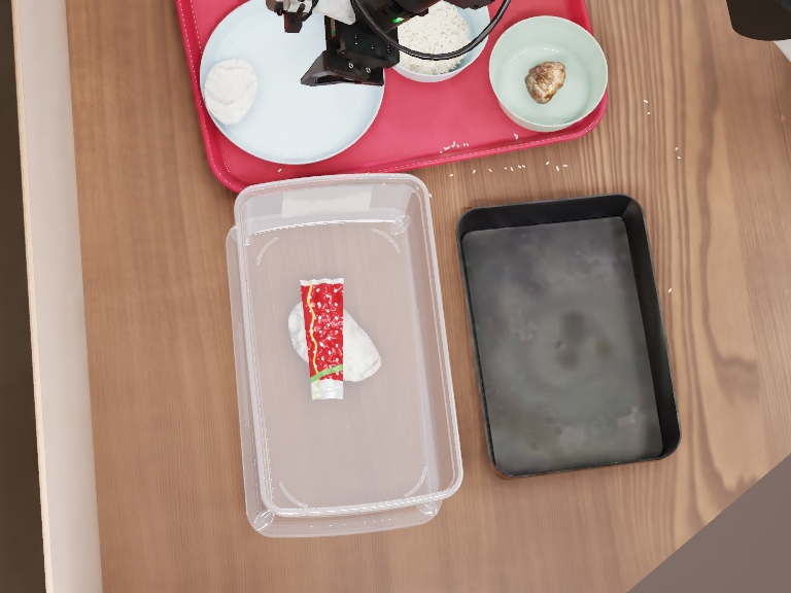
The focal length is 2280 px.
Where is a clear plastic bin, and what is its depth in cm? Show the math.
Position in the image: (316, 447)
Opposite edges: (331, 175), (364, 513)
Apparent size = √((364 - 331)² + (513 - 175)²) = 340 px
True size ≈ 32.5 cm
Distance = focal length · true size / apparent size = 2280 · 32.5 / 340 = 217.9 cm
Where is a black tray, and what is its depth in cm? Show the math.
Position in the image: (598, 320)
Opposite edges: (549, 199), (588, 470)
Apparent size = √((588 - 549)² + (470 - 199)²) = 274 px
True size ≈ 27.0 cm
Distance = focal length · true size / apparent size = 2280 · 27.0 / 274 = 224.7 cm
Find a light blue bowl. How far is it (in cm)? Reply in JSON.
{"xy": [463, 62], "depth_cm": 232.3}
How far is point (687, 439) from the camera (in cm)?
223.9
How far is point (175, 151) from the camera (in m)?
2.29
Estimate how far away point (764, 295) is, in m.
2.29
